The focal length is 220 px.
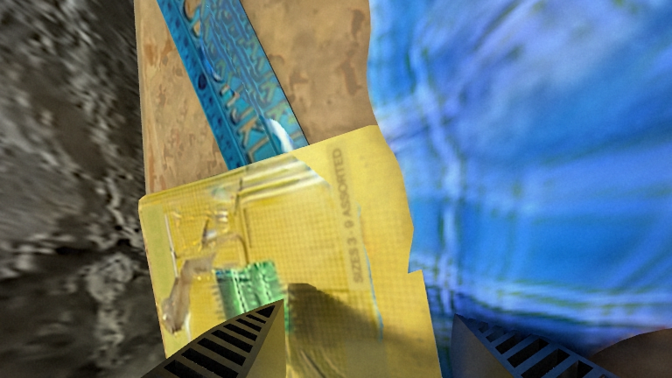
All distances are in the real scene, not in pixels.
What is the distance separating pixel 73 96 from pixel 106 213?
59 millimetres

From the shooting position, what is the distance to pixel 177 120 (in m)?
0.112

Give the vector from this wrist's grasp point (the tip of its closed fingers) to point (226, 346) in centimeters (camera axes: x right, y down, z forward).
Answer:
(-3.1, -1.2, -2.1)

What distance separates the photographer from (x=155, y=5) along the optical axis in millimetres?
112

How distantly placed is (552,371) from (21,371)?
18.3cm

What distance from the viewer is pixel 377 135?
60 millimetres

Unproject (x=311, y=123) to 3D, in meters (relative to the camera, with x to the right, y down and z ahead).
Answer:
(-0.009, -0.024, 0.081)

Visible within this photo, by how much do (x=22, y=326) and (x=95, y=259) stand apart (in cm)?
3.2

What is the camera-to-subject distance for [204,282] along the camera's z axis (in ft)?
0.313

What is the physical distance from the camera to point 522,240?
4.0 centimetres

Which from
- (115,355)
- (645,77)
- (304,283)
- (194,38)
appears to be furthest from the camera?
(115,355)

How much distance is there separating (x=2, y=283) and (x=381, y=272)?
0.497 feet

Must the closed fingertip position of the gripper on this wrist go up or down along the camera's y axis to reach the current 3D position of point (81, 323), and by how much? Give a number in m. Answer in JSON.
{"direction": "down", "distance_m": 0.021}

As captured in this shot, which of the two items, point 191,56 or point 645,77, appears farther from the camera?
point 191,56

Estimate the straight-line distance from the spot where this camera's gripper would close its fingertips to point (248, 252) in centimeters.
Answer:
4.9

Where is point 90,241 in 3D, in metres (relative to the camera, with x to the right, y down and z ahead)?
(-0.128, 0.027, 0.117)

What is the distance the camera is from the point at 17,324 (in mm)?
93

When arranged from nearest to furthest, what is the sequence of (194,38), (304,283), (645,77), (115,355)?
(645,77)
(304,283)
(194,38)
(115,355)

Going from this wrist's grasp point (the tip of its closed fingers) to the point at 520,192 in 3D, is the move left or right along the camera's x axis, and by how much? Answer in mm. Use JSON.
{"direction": "right", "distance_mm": 21}

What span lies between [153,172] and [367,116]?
0.123 metres

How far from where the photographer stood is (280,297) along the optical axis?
8.1cm

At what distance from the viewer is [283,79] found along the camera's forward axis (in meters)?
0.085

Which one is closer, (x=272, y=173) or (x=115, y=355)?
(x=272, y=173)

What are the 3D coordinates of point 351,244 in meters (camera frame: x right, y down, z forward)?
(0.005, 0.017, 0.067)

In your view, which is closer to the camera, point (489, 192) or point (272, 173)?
point (489, 192)

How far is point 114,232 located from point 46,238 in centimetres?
2.4

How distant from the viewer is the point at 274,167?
77 mm
